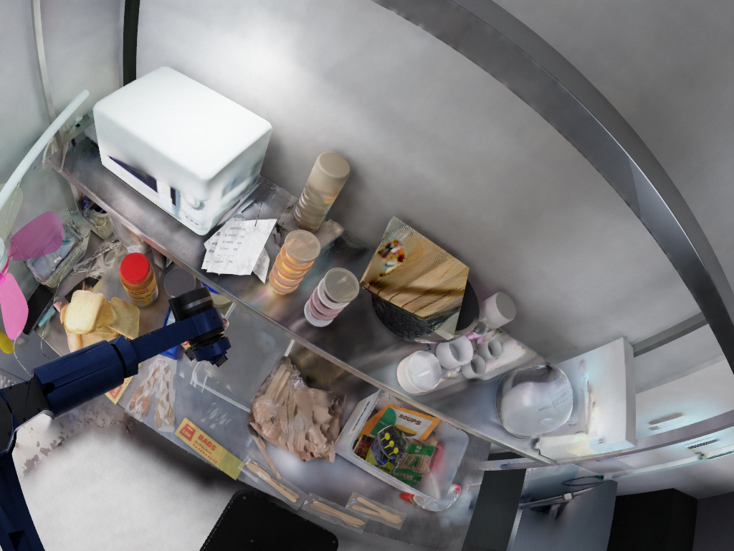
camera depth of the yellow paper packet at <198, 443> (centimetres) ... 70
the rounded container at <531, 412> vs the pink fan at <30, 239> nearer camera ... pink fan
the wood-patterned board at <410, 267> depth estimate (centimetres) ... 64
the white countertop appliance at <150, 124> to point <403, 235> dist (centimetres) ... 53
